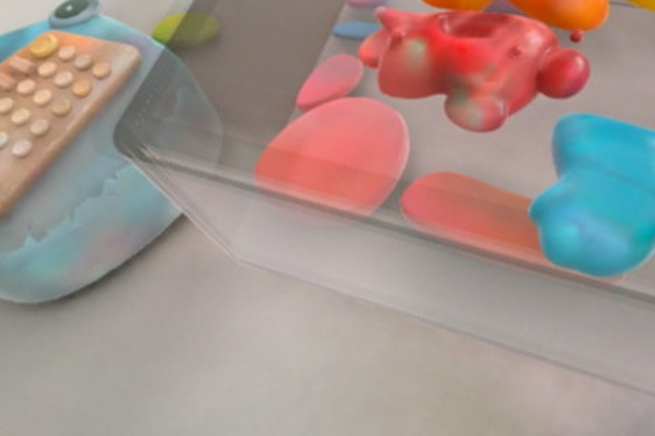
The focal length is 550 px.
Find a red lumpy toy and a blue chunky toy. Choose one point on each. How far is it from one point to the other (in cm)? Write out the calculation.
Red lumpy toy: pixel (499, 78), depth ≈ 17.6 cm
Blue chunky toy: pixel (631, 206), depth ≈ 15.1 cm
Gap across the image ≈ 5.0 cm
Depth gap = 17.6 − 15.1 = 2.5 cm
Total distance = √(gap across the image² + depth gap²) = √(5.0² + 2.5²) = 5.6 cm
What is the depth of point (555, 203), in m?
0.157
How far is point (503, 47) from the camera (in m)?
0.176
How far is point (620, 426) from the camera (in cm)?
24.8
